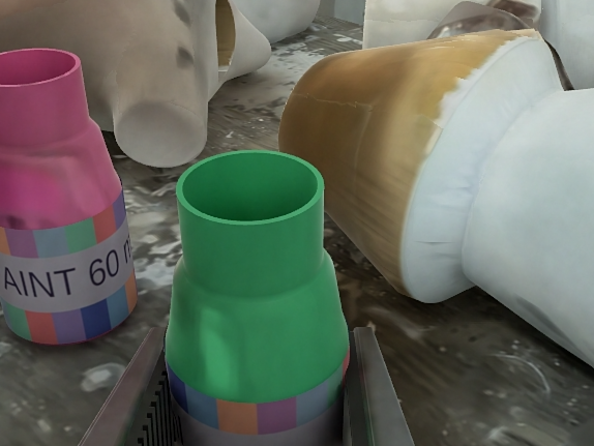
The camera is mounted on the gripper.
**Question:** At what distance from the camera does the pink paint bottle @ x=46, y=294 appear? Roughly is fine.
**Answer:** Around 0.21 m.

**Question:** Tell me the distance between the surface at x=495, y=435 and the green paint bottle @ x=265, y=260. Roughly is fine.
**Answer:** Around 0.09 m.

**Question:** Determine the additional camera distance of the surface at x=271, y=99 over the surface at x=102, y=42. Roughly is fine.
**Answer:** Around 0.09 m.

